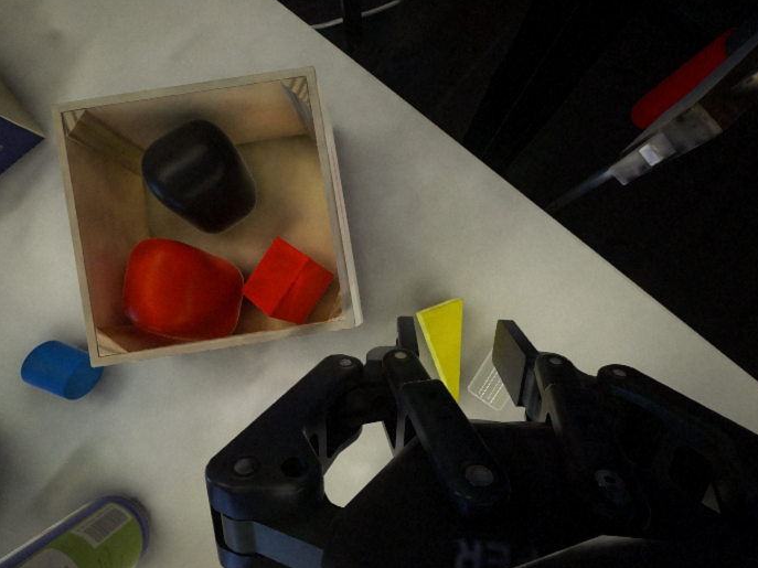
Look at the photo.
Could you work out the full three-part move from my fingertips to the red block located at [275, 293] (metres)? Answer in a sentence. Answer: In gripper coordinates, the offset from the fingertips to the red block located at [275, 293] is 0.092 m to the left, 0.007 m up and 0.038 m forward.
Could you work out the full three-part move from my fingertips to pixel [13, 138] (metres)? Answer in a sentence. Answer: In gripper coordinates, the offset from the fingertips to pixel [13, 138] is 0.261 m to the left, 0.088 m up and 0.096 m forward.
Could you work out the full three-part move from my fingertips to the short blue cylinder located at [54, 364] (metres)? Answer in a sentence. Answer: In gripper coordinates, the offset from the fingertips to the short blue cylinder located at [54, 364] is 0.223 m to the left, 0.036 m down and 0.035 m forward.
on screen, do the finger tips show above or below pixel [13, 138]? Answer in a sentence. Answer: In the frame, the finger tips are below pixel [13, 138].
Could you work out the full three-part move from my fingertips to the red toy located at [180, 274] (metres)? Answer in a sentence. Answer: In gripper coordinates, the offset from the fingertips to the red toy located at [180, 274] is 0.139 m to the left, 0.020 m up and 0.033 m forward.
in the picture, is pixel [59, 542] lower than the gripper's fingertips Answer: Yes.
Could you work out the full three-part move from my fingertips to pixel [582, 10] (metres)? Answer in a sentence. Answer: In gripper coordinates, the offset from the fingertips to pixel [582, 10] is 0.098 m to the right, 0.168 m up and 0.146 m forward.
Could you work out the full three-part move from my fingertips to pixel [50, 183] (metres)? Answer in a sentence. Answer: In gripper coordinates, the offset from the fingertips to pixel [50, 183] is 0.251 m to the left, 0.061 m up and 0.101 m forward.
